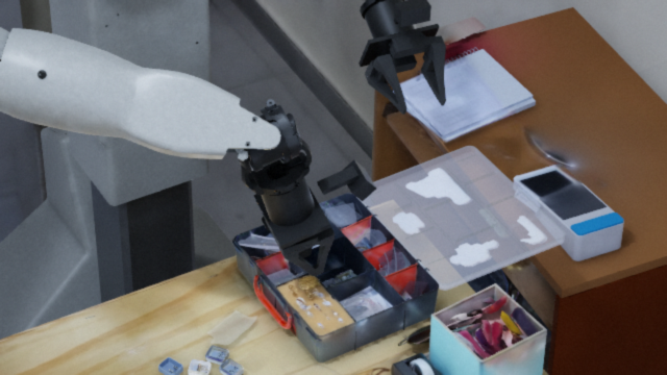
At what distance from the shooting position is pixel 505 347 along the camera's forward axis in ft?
7.94

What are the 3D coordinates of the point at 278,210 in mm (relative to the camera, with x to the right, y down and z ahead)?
(-65, 28, 2439)

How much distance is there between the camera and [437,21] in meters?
3.85

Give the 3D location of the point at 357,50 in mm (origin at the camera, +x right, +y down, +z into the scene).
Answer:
(51, -283, 4214)

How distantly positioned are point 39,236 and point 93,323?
88.3 centimetres

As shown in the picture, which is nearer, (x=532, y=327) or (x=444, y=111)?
(x=532, y=327)

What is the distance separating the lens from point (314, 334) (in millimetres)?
2487

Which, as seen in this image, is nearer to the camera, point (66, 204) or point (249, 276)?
point (249, 276)

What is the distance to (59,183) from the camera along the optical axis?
3.36 meters

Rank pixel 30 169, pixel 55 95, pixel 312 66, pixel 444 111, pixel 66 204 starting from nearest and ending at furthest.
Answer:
pixel 55 95 < pixel 444 111 < pixel 66 204 < pixel 30 169 < pixel 312 66

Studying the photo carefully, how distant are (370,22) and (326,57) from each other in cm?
160.9

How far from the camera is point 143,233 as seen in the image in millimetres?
3106

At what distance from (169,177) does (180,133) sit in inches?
27.86

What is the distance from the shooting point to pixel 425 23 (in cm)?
389.4

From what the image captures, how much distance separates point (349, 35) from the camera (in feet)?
13.88

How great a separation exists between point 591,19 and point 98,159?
2.863 feet

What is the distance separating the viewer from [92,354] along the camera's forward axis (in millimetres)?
2526

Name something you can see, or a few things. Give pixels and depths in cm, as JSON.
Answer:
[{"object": "organizer case", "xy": [463, 222], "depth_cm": 266.3}, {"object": "plastic bag", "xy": [223, 333], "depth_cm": 255.0}]
